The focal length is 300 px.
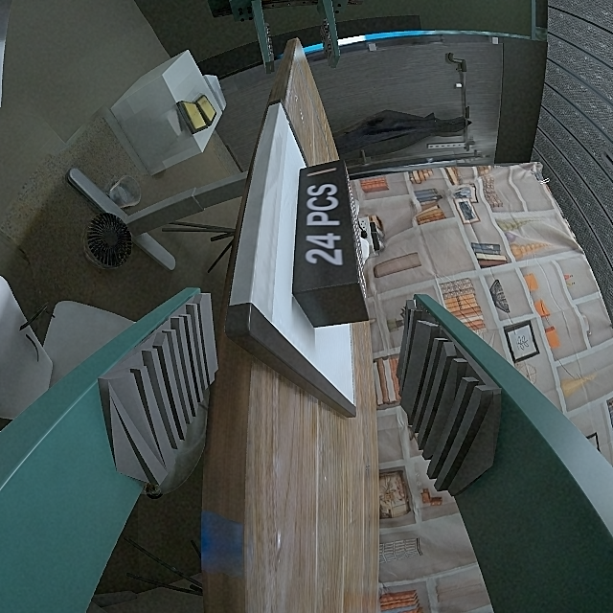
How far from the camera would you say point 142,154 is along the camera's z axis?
3.603 feet

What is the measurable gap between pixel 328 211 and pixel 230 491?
177mm

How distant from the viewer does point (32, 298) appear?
2.039 feet

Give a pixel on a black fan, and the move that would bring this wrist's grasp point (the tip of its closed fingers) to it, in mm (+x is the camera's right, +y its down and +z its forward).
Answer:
(101, 245), offset (-688, -211, 749)

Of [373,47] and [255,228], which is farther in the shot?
[373,47]

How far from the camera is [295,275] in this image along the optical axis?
177mm

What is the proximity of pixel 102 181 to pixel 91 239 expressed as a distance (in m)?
0.302

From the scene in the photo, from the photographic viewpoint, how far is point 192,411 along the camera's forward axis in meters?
0.063

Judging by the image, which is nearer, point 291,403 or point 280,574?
point 280,574

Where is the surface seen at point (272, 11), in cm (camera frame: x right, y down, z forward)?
(-19.0, -164.9, 109.3)

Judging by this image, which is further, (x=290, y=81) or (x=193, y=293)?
(x=290, y=81)

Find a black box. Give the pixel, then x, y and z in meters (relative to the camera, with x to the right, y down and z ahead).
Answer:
(318, 267), at (0.007, -0.023, 0.175)

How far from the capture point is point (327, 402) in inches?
9.72

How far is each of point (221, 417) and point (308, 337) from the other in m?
0.083

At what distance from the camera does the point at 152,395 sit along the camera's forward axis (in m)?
0.044

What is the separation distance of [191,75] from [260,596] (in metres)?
1.588

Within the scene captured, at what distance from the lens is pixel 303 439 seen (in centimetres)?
18.7

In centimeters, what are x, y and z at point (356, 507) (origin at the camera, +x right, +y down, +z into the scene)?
(6.9, 27.7, 34.6)

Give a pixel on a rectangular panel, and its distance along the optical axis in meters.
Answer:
(265, 254), 0.141 meters

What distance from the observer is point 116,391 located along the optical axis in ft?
0.116
